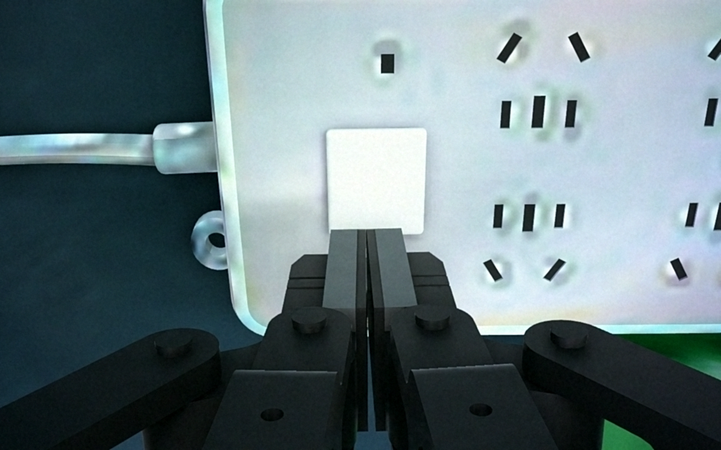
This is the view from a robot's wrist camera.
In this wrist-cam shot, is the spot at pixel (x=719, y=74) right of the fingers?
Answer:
yes
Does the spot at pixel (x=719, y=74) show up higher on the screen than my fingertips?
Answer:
yes
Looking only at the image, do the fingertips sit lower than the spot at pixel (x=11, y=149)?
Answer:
yes
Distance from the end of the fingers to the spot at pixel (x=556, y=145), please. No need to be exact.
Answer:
approximately 2 in
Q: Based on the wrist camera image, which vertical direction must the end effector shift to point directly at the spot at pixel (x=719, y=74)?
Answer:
up
